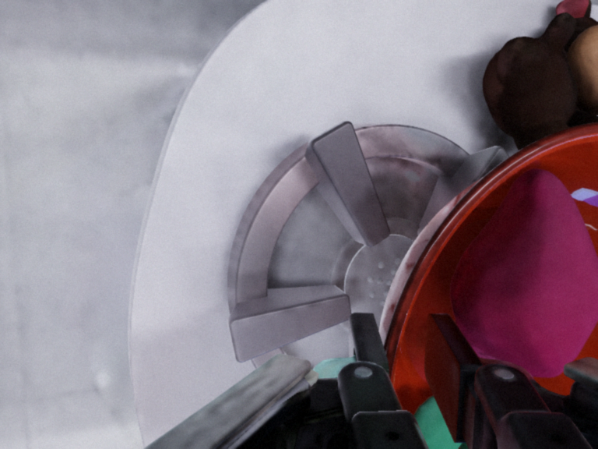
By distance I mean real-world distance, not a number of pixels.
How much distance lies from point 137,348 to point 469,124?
0.170 meters

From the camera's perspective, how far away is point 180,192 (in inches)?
7.78

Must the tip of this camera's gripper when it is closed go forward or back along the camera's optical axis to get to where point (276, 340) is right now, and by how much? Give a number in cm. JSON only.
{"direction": "forward", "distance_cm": 2.6}

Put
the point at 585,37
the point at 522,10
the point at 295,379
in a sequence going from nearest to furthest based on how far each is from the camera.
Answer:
the point at 295,379
the point at 585,37
the point at 522,10

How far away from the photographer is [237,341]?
19.0cm

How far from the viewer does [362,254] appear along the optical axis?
8.45 inches

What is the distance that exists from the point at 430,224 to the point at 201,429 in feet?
0.345

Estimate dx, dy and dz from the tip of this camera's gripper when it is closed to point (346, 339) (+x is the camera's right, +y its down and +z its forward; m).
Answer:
(-0.012, 0.011, 0.054)

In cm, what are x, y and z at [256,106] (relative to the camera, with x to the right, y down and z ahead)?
(-1.6, -4.5, 20.2)

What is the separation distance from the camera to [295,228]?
21.1 cm

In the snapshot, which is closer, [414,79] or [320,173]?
[320,173]

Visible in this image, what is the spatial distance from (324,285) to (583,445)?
0.129 m

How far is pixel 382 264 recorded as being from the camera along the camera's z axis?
21.8 cm

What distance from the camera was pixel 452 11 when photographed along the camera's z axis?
0.224 meters

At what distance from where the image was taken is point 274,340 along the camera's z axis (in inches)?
7.68

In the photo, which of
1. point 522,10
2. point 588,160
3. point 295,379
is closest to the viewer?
point 295,379

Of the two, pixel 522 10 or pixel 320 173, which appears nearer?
pixel 320 173

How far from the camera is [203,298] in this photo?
20.9cm

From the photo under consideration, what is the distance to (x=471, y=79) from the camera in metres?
0.233

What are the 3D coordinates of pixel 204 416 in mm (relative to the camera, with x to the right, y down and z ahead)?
(-18, 36, 99)

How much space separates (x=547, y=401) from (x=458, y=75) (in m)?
0.152

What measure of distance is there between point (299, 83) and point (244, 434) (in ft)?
0.467

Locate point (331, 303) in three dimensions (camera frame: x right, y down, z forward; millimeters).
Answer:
(12, 30, 201)

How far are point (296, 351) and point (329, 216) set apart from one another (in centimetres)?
5.9

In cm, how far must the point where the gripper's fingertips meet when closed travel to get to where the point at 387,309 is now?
1.1

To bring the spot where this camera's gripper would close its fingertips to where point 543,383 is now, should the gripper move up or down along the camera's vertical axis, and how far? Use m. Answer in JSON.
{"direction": "down", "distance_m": 0.034}
